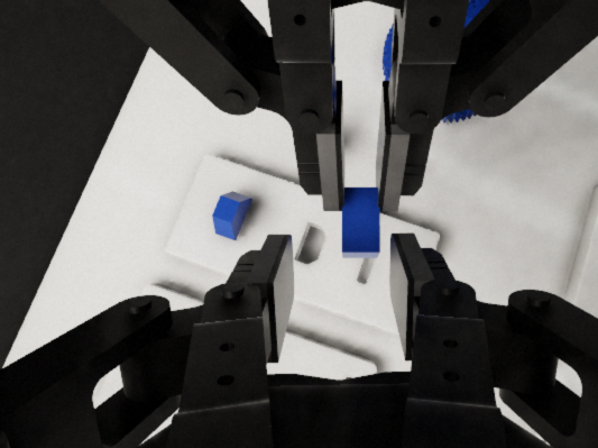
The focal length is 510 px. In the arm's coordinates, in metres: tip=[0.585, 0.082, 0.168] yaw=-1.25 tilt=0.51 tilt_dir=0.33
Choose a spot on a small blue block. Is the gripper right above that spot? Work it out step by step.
Small blue block: pixel (230, 210)
Where the gripper would land: (344, 285)
Error right in the image ≈ -0.047 m
Error up in the image ≈ 0.032 m
Image right, in the arm's axes = (cos(yaw), sin(yaw)) = (cos(-1.25), sin(-1.25)) = (0.315, -0.949)
Image up, in the arm's axes = (-sin(yaw), cos(yaw)) = (0.949, 0.315)
Move = error right × image right + error up × image up = -0.047 × (0.315, -0.949) + 0.032 × (0.949, 0.315) = (0.016, 0.055) m
Goal = tip + move = (0.585, 0.082) + (0.016, 0.055) = (0.601, 0.137) m
Length of the move = √(0.016² + 0.055²) = 0.057 m
Lined up (within 0.02 m)? 0.057 ≥ 0.02, so no
